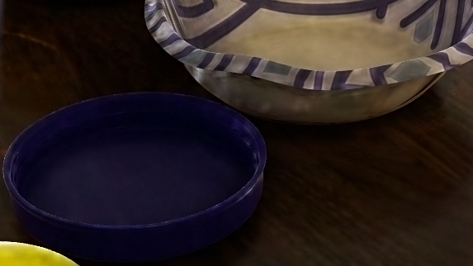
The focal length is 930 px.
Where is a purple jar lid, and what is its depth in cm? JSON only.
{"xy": [172, 179], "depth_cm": 34.5}
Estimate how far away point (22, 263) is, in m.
0.238
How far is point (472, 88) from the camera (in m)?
0.394
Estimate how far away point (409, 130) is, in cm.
36.9
